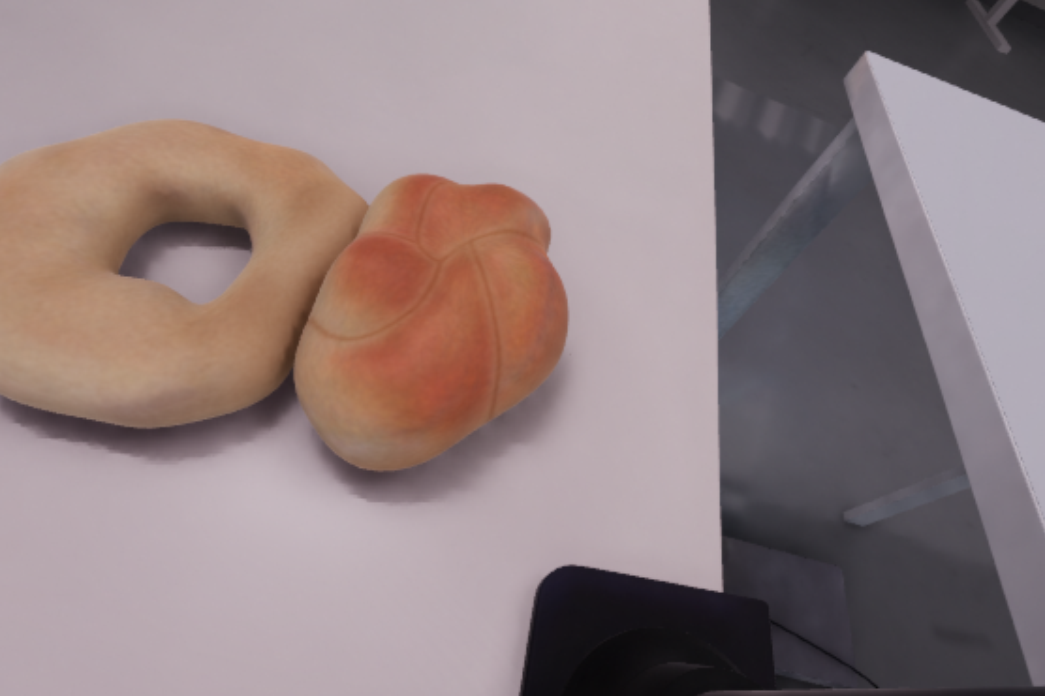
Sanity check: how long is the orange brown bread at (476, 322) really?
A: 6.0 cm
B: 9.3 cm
B: 9.3 cm
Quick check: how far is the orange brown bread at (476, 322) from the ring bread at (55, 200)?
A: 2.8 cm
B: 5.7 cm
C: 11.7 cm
C: 11.7 cm
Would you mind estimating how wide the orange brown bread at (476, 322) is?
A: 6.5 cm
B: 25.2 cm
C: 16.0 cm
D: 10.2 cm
A: 6.5 cm
